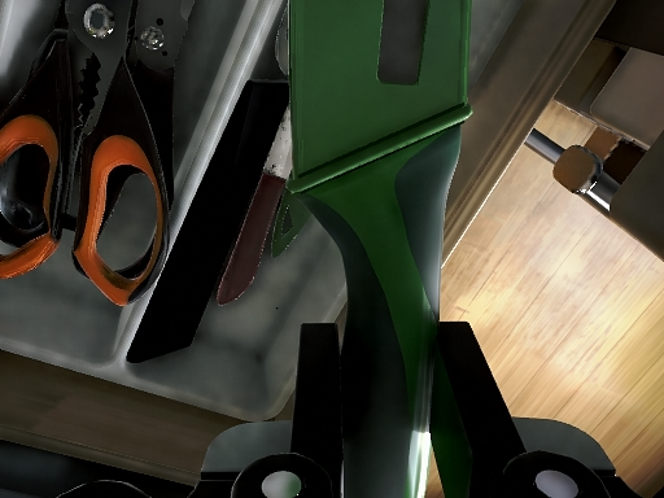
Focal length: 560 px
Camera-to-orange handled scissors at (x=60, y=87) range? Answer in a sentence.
It's 24.2 centimetres away.
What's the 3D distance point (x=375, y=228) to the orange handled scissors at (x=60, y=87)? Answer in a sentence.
It's about 20.7 centimetres.
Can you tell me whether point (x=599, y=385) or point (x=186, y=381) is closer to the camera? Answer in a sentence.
Point (x=186, y=381) is the nearer one.
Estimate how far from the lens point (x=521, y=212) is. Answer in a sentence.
It's roughly 119.3 centimetres from the lens.
